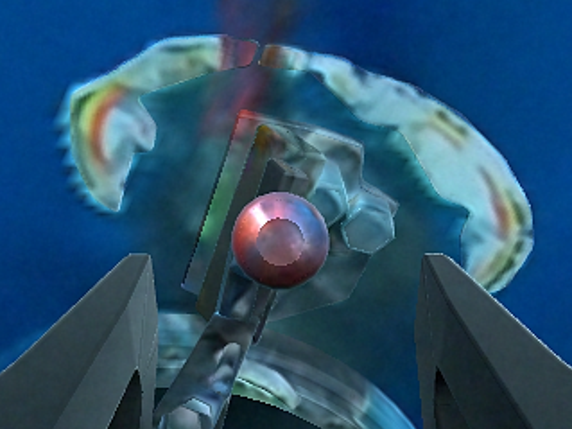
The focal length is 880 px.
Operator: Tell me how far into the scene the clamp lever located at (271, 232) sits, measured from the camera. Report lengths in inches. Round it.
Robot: Around 5 in.
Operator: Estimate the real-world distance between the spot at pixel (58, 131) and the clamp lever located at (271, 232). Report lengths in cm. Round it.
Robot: Around 11 cm.
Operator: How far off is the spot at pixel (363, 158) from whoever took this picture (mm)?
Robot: Around 205 mm.
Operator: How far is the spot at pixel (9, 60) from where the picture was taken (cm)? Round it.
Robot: Around 20 cm.
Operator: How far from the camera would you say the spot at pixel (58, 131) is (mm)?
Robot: Around 213 mm.
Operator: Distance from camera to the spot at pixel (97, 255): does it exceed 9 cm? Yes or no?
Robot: Yes.
